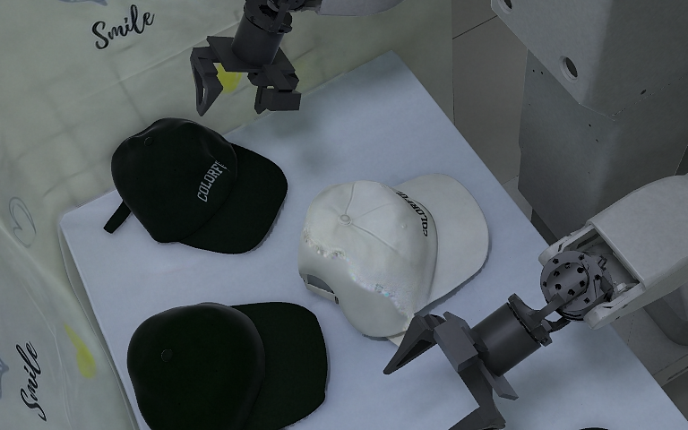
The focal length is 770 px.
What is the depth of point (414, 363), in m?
1.002
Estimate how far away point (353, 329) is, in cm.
103.8
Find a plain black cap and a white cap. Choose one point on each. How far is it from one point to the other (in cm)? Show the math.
Plain black cap: at (228, 358), depth ≈ 93.1 cm
White cap: at (368, 261), depth ≈ 91.8 cm
Gap across the image ≈ 20.6 cm
Depth gap = 93.1 - 91.8 = 1.3 cm
Straight-line distance = sqrt(gap across the image^2 + depth gap^2) = sqrt(20.6^2 + 1.3^2) = 20.6 cm
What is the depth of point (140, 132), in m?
1.148
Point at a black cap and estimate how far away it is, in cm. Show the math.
Location: (226, 188)
Edges: (111, 169), (283, 200)
Span in pixels = sqrt((283 - 111)^2 + (200 - 169)^2) = 175 px
Physical span ≈ 25.8 cm
Depth = focal length * physical span / span in pixels = 770 * 25.8 / 175 = 113.5 cm
